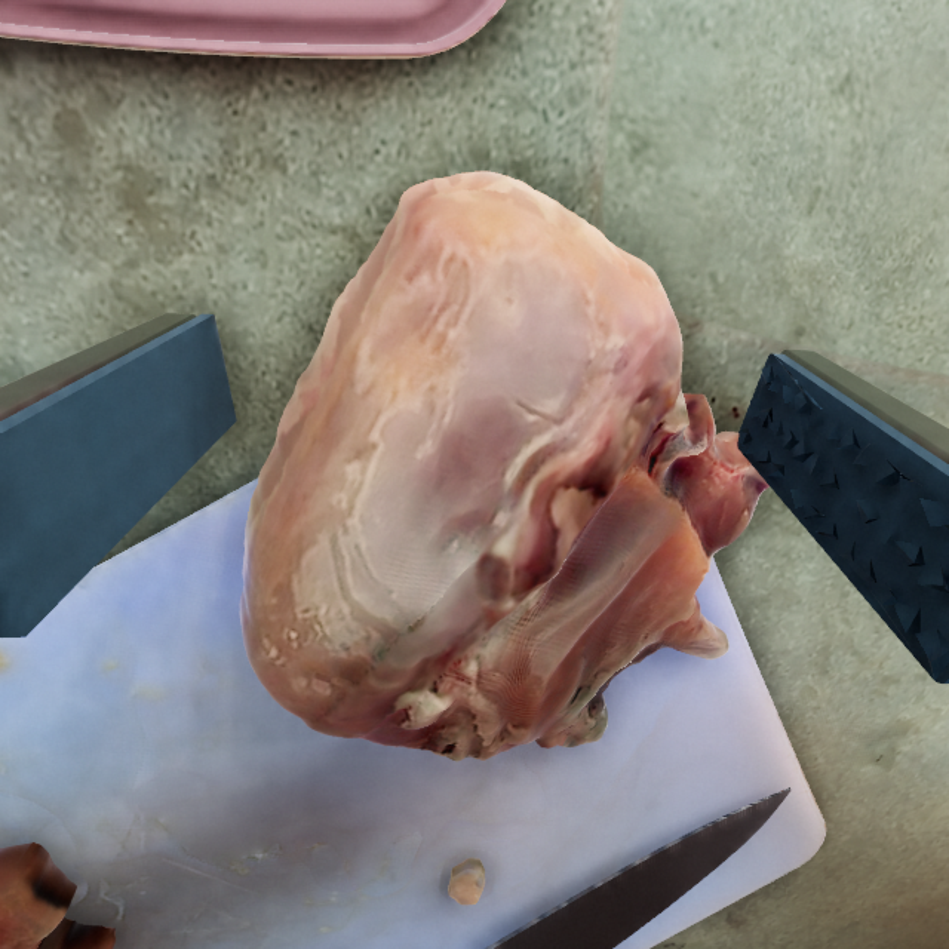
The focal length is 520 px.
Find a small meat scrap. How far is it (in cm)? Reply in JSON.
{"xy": [470, 887], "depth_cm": 14.3}
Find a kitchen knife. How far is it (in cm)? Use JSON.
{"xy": [709, 847], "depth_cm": 15.3}
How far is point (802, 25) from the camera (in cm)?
11.0
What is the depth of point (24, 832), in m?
0.12
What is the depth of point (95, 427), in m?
0.06
